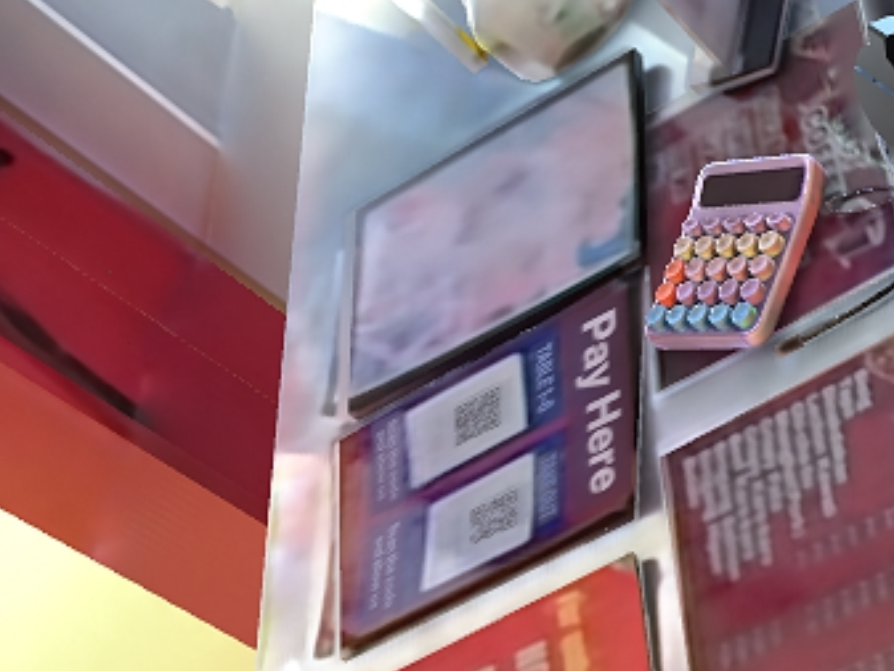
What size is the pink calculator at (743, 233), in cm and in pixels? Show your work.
True span ≈ 15.1 cm
Endpoints: (702, 347), (771, 156)
Apparent span = sqrt((771 - 702)^2 + (347 - 156)^2) = 203 px
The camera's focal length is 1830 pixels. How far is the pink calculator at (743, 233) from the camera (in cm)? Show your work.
Depth = focal length * true span / apparent span = 1830 * 15.1 / 203 = 136.1 cm
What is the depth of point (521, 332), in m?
1.423
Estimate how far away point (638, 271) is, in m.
1.368
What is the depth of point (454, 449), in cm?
138.6
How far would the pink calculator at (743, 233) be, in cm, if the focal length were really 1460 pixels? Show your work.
Depth = focal length * true span / apparent span = 1460 * 15.1 / 203 = 108.6 cm
